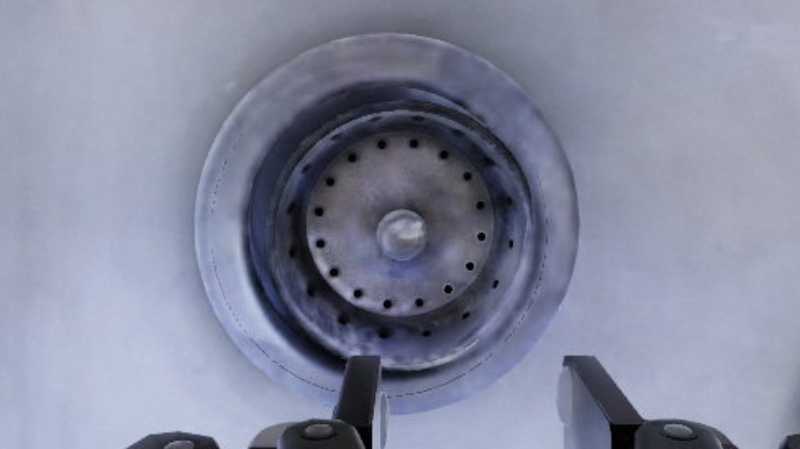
**The sink drain strainer — how wide is it in reality? Tell me briefly.**
About 3.2 inches across.

**What depth does the camera see the sink drain strainer at? Answer in a sentence.**
I'd say 9.6 inches.

